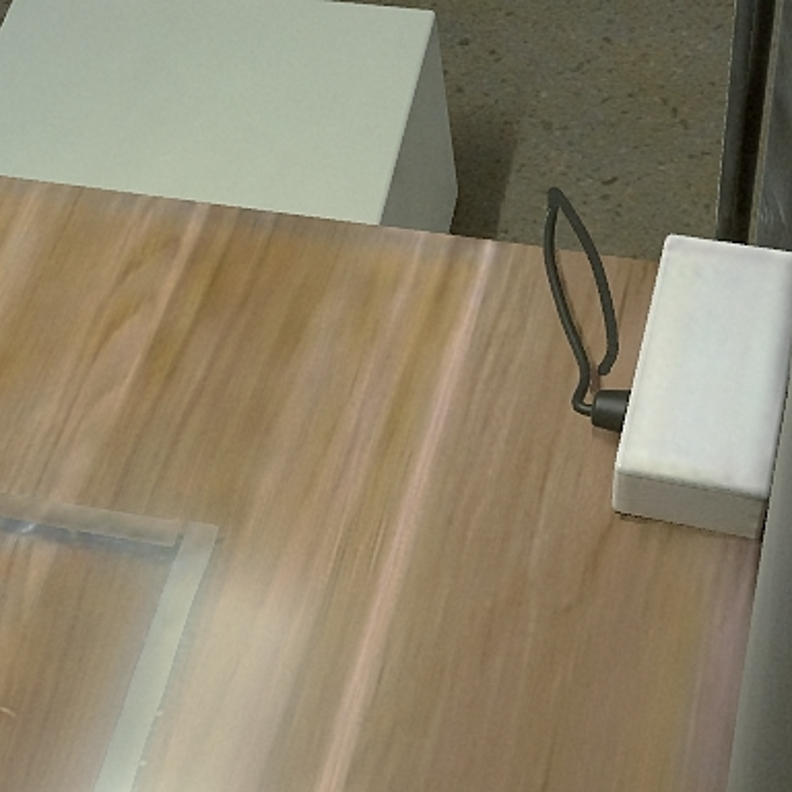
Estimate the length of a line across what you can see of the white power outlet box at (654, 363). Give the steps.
Real size: about 14.5 cm
Opposite edges: (630, 515), (676, 235)
Size in pixels = sqrt((676 - 630)^2 + (515 - 235)^2) = 284 px
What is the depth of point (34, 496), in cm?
80.2
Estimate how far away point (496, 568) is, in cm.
73.8
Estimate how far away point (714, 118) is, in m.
1.993
